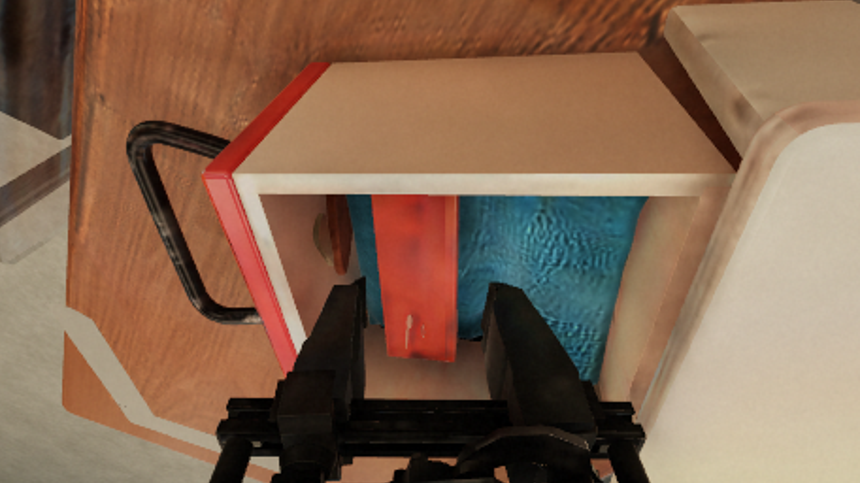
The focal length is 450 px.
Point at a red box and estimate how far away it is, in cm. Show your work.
Location: (430, 233)
Opposite edges: (379, 278), (457, 278)
Apparent size = 457 - 379 = 78 px
Actual size ≈ 2.8 cm
Distance from the camera = focal length × actual size / apparent size = 450 × 2.8 / 78 = 16.2 cm
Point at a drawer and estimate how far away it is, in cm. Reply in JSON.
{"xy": [461, 138], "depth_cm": 11.6}
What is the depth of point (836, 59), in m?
0.105
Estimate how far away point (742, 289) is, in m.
0.091
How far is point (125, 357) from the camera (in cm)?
32.7
